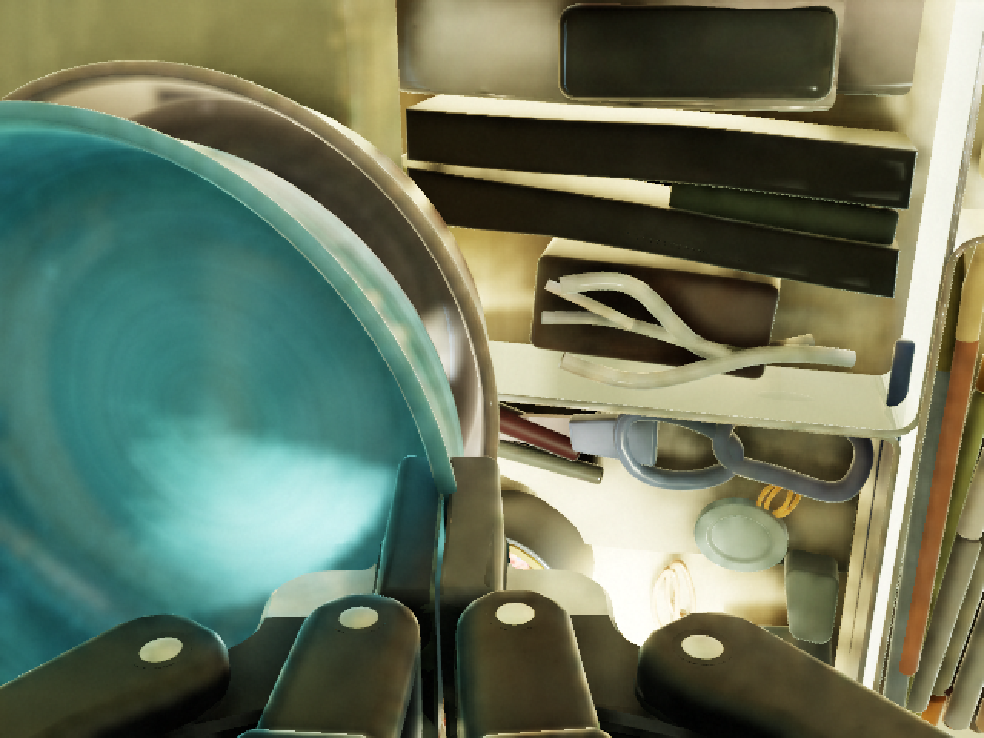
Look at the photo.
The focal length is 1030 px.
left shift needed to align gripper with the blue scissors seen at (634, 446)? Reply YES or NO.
NO
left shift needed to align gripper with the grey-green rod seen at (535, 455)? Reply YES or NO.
NO
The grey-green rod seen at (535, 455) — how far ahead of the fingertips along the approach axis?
25.6 cm
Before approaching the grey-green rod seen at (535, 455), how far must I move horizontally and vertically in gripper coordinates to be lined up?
right 2.4 cm; down 11.5 cm
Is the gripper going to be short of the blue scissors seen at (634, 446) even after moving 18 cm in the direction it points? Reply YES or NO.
YES
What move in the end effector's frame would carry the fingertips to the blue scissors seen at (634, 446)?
right 6.3 cm; down 10.4 cm; forward 24.2 cm
